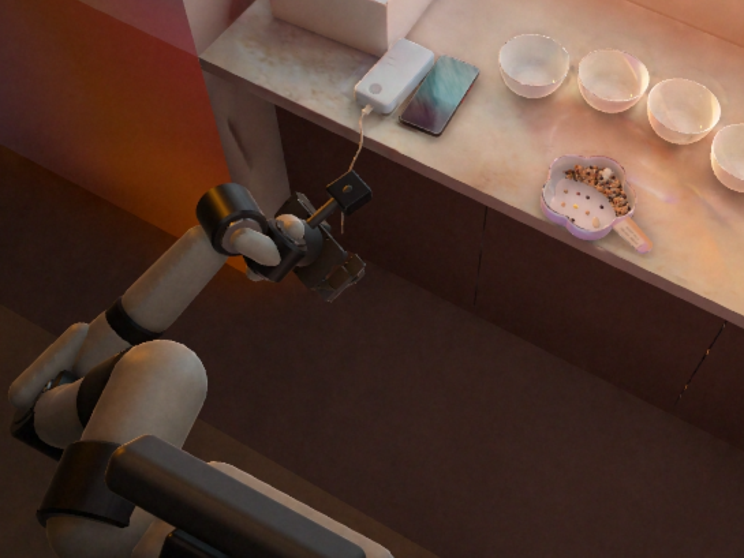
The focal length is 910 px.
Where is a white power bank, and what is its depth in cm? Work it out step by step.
Location: (385, 90)
Edges: (376, 62), (411, 91)
Size in the image = sqrt((411 - 376)^2 + (91 - 62)^2) = 45 px
Physical size ≈ 7.7 cm
Distance = focal length * physical size / size in the image = 910 * 7.7 / 45 = 155.7 cm
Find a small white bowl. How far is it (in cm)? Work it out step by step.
Location: (690, 105)
Edges: (647, 111), (720, 111)
Size in the image = 720 - 647 = 73 px
Physical size ≈ 12.4 cm
Distance = focal length * physical size / size in the image = 910 * 12.4 / 73 = 154.6 cm
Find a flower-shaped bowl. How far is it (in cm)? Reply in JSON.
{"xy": [554, 180], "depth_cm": 143.9}
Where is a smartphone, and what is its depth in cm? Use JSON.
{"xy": [451, 78], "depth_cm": 153.6}
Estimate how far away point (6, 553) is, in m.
1.781
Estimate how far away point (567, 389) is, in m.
2.053
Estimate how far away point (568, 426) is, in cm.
200.4
